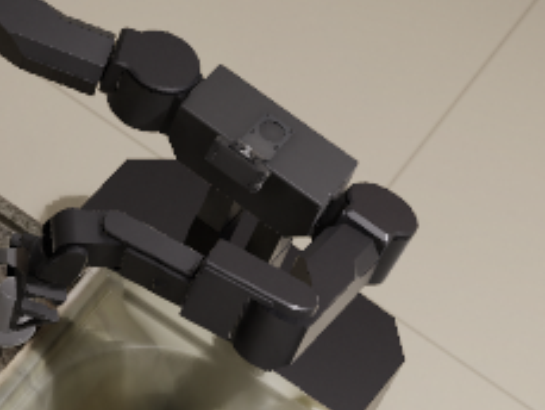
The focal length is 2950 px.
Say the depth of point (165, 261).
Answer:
~4.07 m
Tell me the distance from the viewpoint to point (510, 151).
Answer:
~5.78 m
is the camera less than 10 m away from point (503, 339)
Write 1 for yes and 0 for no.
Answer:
1
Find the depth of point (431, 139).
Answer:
~5.74 m
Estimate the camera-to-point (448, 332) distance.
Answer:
~5.49 m
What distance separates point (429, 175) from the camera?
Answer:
~5.69 m
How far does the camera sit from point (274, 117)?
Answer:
~4.41 m
